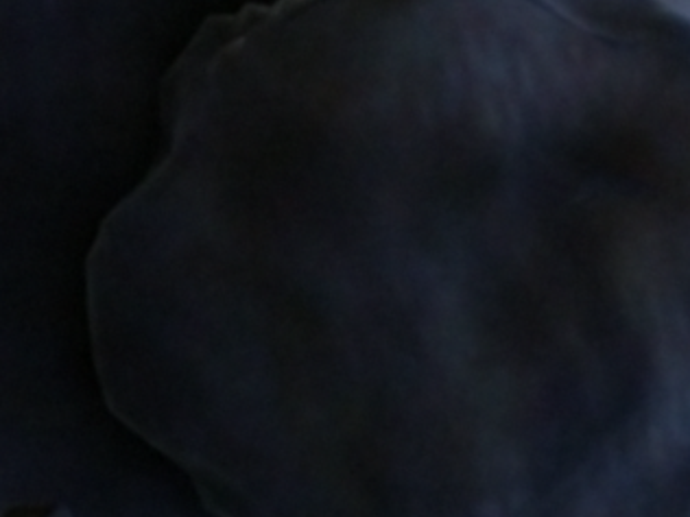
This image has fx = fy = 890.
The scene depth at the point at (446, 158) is 0.153 meters.
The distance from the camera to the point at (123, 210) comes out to 0.174 meters.
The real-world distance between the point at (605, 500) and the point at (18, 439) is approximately 0.119 meters.
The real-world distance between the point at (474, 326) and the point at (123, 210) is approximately 0.071 meters.
